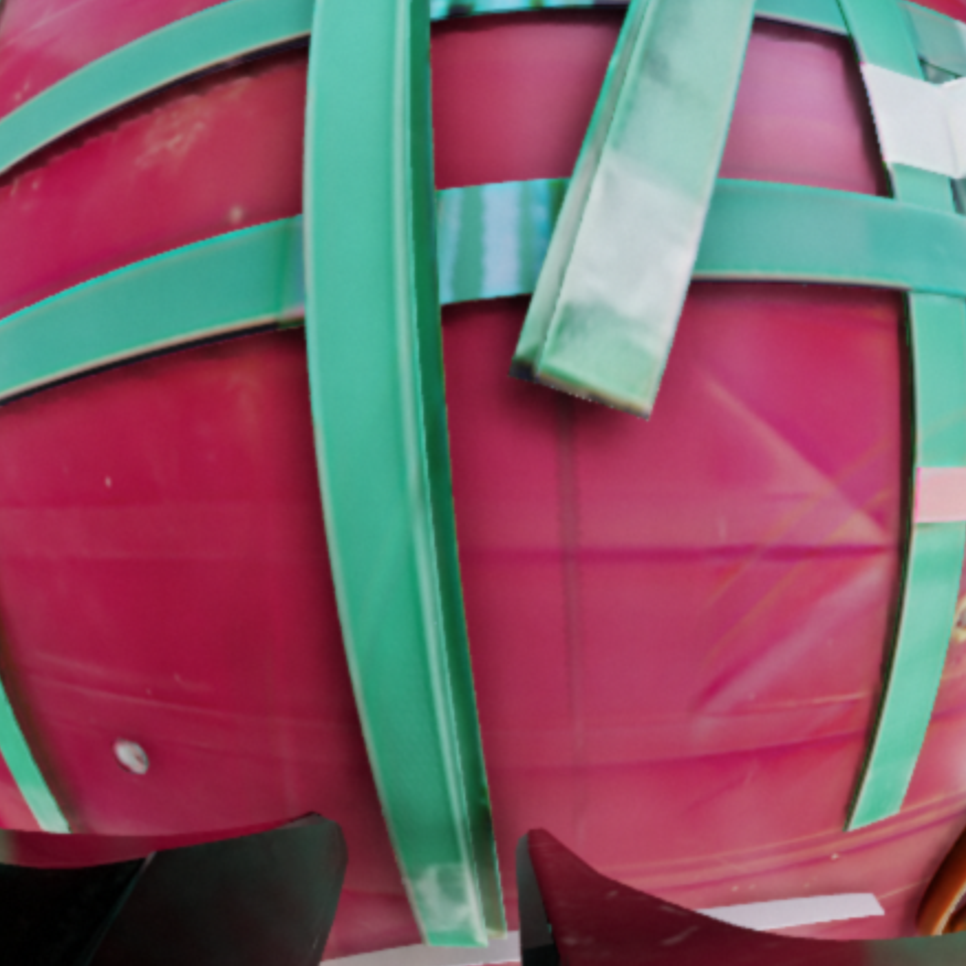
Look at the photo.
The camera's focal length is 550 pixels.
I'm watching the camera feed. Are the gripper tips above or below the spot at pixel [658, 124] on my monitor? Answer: Below.
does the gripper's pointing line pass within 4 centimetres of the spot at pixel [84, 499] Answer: No.
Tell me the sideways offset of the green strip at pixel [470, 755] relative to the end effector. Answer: Right: 0.9 centimetres.
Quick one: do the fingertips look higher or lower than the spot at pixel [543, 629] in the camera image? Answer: Lower.
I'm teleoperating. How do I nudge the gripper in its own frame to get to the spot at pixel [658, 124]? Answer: Right: 3.6 centimetres / up: 10.8 centimetres / forward: 1.4 centimetres.
